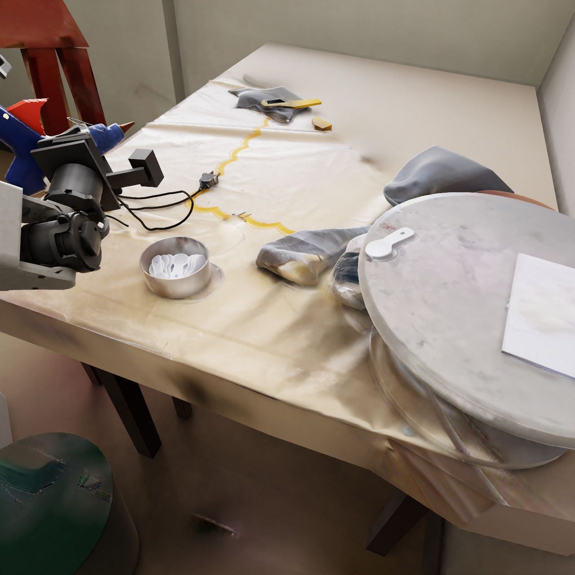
Could you tell me how far apart point (355, 510) and the grey towel located at (281, 255) really are?
88.1 cm
If I'm looking through this camera, how far away is the dark grey rag located at (250, 96)?
106.2 cm
What's the length of the vector from the dark grey rag located at (250, 96) to point (539, 337)?
93.6 cm
